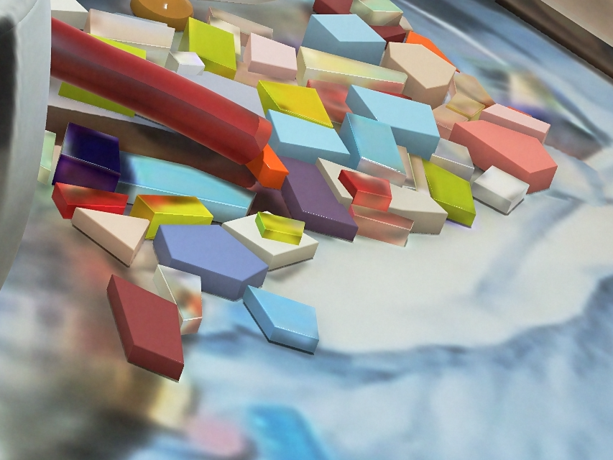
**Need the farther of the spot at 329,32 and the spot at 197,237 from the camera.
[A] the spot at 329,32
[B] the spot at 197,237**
[A] the spot at 329,32

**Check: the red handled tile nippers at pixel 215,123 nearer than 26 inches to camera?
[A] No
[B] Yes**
[B] Yes

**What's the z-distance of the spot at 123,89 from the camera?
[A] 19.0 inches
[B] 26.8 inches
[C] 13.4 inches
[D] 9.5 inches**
[A] 19.0 inches

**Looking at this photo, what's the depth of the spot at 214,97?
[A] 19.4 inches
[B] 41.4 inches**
[A] 19.4 inches

